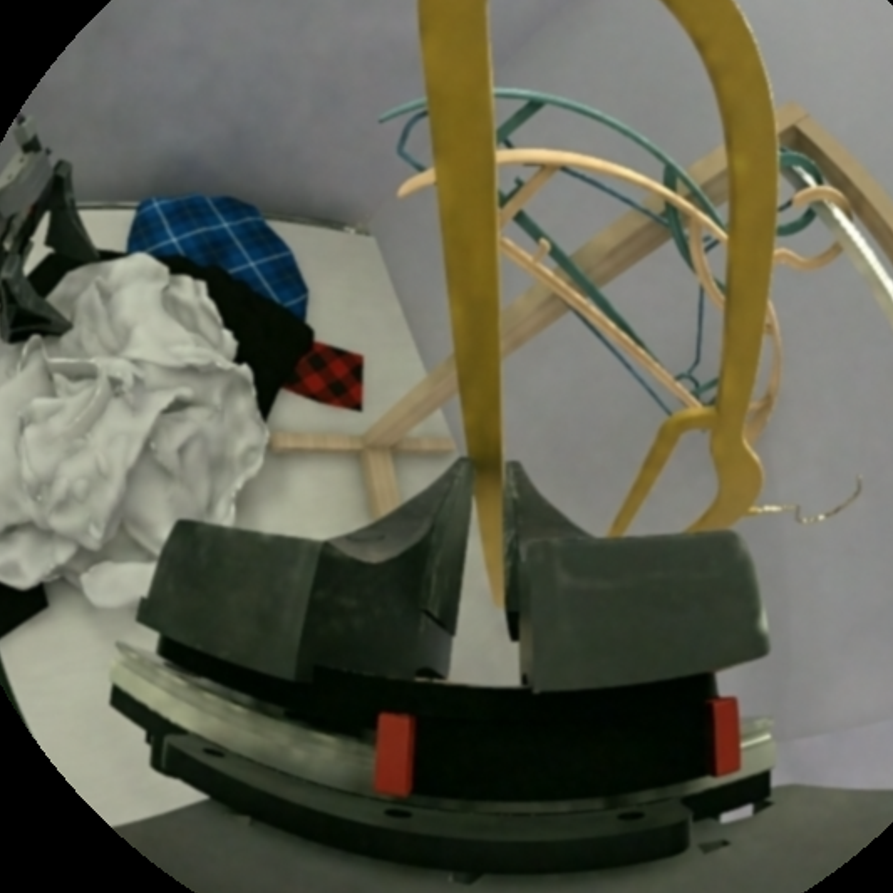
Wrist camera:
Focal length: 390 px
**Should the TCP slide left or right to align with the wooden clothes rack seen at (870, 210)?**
Right.

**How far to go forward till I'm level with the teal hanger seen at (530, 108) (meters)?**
Approx. 0.160 meters.

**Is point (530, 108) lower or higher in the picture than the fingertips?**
Higher.

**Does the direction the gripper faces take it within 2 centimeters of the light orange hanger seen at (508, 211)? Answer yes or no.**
No.

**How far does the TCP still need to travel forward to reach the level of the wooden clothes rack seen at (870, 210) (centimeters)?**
Approx. 11.2 centimeters.

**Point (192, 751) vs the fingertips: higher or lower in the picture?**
Lower.

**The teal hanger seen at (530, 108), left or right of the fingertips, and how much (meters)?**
0.018 meters right.

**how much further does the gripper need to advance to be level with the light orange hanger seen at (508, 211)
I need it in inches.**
Approx. 5.4 inches.

